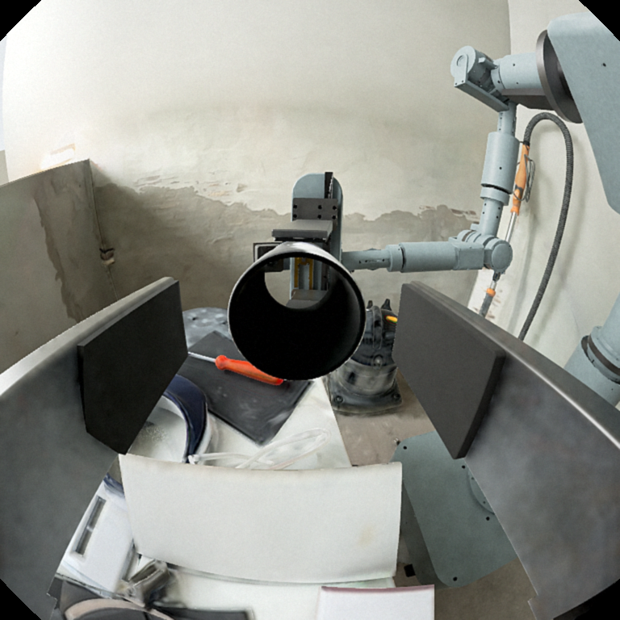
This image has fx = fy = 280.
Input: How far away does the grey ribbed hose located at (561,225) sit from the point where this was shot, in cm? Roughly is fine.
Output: Close to 91 centimeters.
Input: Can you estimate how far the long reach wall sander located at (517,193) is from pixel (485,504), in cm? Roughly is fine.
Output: The distance is about 139 centimeters.
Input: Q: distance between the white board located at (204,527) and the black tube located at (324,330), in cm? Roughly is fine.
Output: The distance is about 22 centimeters.
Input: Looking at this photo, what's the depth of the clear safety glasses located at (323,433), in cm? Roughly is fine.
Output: Estimated at 32 centimeters.
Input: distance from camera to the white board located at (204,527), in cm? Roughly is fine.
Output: 19 centimeters or so.
